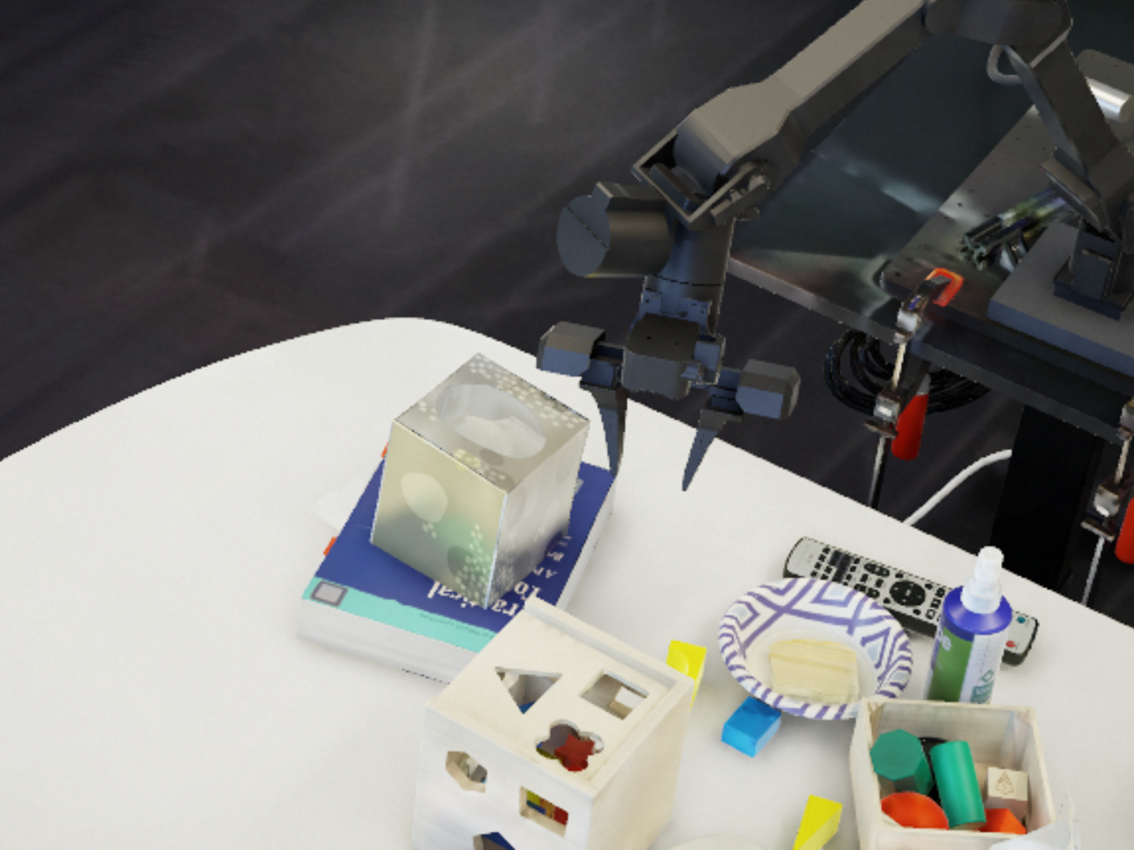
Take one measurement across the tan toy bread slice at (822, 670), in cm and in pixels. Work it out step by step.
Physical span ≈ 6.9 cm
Edges: (769, 665), (857, 674)
Span in pixels = √((857 − 769)² + (674 − 665)²) = 88 px
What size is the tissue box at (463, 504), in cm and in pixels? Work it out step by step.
Physical span ≈ 16.8 cm
Edges: (422, 573), (534, 386)
Span in pixels = √((534 − 422)² + (573 − 386)²) = 218 px
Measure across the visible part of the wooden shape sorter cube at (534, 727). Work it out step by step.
Physical span ≈ 19.2 cm
Edges: (424, 717), (684, 742)
Span in pixels = √((684 − 424)² + (742 − 717)²) = 261 px
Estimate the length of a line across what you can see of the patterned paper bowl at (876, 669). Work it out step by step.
Physical span ≈ 14.9 cm
Edges: (720, 648), (910, 648)
Span in pixels = 910 − 720 = 190 px
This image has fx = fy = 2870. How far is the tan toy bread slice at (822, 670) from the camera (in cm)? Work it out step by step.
Depth = focal length × physical span / span in pixels = 2870 × 6.9 / 88 = 225.0 cm
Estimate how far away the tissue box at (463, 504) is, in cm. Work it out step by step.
Depth = focal length × physical span / span in pixels = 2870 × 16.8 / 218 = 221.2 cm
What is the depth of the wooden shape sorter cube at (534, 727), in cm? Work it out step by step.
Depth = focal length × physical span / span in pixels = 2870 × 19.2 / 261 = 211.1 cm
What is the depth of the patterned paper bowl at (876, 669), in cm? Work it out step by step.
Depth = focal length × physical span / span in pixels = 2870 × 14.9 / 190 = 225.1 cm
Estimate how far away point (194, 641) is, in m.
2.20
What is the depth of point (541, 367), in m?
2.07
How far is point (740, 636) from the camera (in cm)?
223.4
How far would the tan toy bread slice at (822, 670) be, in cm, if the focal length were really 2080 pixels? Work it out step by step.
Depth = focal length × physical span / span in pixels = 2080 × 6.9 / 88 = 163.1 cm
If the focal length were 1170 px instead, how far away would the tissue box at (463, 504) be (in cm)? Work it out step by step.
Depth = focal length × physical span / span in pixels = 1170 × 16.8 / 218 = 90.2 cm
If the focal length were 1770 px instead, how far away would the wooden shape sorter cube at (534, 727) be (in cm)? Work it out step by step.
Depth = focal length × physical span / span in pixels = 1770 × 19.2 / 261 = 130.2 cm
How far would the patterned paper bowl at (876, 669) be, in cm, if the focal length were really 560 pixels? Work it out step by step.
Depth = focal length × physical span / span in pixels = 560 × 14.9 / 190 = 43.9 cm
